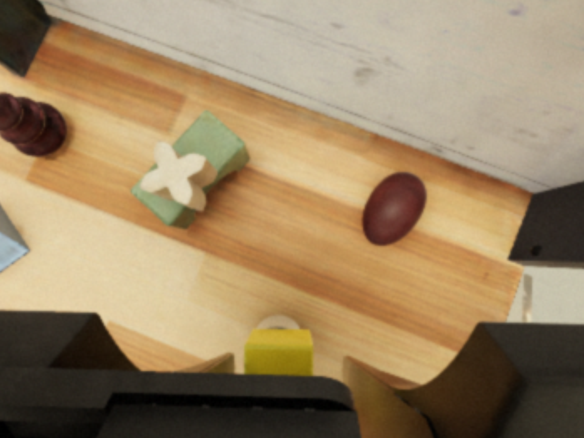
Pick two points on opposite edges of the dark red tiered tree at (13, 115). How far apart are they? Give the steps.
Physical size ~ 2.5 cm
Opposite edges: (6, 140), (19, 97)
Size in pixels = sqrt((19 - 6)**2 + (140 - 97)**2) = 45 px
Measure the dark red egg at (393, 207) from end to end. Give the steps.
Physical size ~ 4.6 cm
Opposite edges: (365, 237), (421, 180)
Size in pixels = sqrt((421 - 365)**2 + (237 - 180)**2) = 80 px
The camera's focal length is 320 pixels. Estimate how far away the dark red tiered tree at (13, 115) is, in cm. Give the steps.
Depth = focal length * physical size / size in pixels = 320 * 2.5 / 45 = 17.8 cm
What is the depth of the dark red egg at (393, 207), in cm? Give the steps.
Depth = focal length * physical size / size in pixels = 320 * 4.6 / 80 = 18.4 cm
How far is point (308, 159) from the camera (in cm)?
20.2
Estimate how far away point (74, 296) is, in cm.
19.7
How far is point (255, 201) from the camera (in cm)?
20.0
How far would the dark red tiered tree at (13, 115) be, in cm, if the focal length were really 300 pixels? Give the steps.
Depth = focal length * physical size / size in pixels = 300 * 2.5 / 45 = 16.7 cm
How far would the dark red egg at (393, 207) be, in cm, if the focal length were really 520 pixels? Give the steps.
Depth = focal length * physical size / size in pixels = 520 * 4.6 / 80 = 29.9 cm
